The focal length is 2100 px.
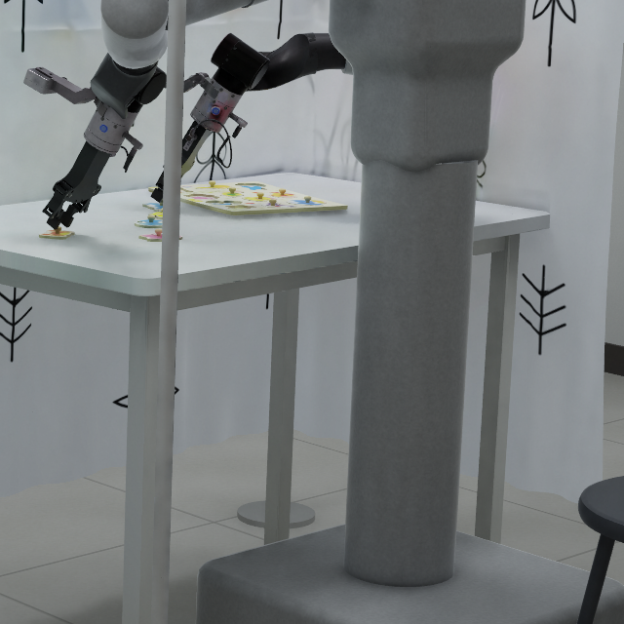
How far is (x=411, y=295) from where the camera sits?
304.6cm

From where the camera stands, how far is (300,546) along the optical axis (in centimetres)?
330.5

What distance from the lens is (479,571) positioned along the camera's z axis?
3.217 meters

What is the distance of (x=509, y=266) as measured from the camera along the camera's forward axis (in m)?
3.598

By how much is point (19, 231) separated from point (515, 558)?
92.0 cm

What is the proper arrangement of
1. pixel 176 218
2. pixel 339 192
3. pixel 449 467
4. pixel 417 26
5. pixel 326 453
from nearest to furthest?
pixel 176 218, pixel 417 26, pixel 449 467, pixel 339 192, pixel 326 453

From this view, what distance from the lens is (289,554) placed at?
10.706 feet

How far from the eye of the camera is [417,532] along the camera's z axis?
10.228 ft

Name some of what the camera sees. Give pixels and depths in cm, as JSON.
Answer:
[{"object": "cream wooden puzzle board", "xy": [193, 197], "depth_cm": 357.8}, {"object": "stool", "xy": [603, 511], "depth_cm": 283.2}]

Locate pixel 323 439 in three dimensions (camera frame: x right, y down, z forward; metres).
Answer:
(0.026, 0.299, 4.939)

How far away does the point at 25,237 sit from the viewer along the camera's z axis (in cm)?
313.4

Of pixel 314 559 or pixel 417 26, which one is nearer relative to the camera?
pixel 417 26

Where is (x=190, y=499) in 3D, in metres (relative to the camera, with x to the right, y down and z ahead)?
(-0.255, 0.394, 4.411)

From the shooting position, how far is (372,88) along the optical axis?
3019 millimetres

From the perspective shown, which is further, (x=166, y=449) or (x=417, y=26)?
(x=417, y=26)

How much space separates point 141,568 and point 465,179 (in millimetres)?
726

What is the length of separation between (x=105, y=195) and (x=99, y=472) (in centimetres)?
114.8

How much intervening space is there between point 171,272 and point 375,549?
2.260ft
